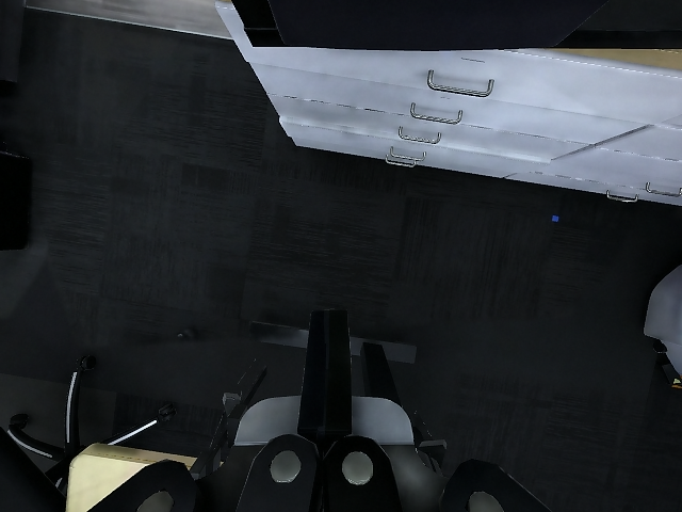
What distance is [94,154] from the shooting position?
1.271m

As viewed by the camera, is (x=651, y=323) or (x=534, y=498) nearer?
(x=534, y=498)

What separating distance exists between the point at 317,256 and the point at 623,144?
96.6 cm

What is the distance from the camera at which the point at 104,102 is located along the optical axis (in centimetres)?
126.0

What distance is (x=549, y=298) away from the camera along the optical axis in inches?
50.21

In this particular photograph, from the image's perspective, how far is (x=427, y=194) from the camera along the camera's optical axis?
125.8 cm

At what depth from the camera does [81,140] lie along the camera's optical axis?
126.9 centimetres

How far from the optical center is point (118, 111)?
4.137 ft

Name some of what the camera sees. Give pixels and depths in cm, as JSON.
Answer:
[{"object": "counter drawer", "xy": [389, 139], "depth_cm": 86.9}]

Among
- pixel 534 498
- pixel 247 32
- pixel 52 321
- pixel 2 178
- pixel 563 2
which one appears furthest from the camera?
pixel 52 321

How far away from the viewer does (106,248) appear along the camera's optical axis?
1293 millimetres

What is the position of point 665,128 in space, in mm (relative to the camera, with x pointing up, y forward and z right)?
(238, 584, 607)

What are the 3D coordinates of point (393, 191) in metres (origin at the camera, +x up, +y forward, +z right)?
(0.260, 1.260, 0.213)

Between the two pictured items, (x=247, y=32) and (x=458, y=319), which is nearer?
(x=247, y=32)

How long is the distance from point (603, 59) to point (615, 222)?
1106mm

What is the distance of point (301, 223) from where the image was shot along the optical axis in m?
1.273

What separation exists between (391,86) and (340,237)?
0.727 m

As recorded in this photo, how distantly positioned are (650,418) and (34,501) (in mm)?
2192
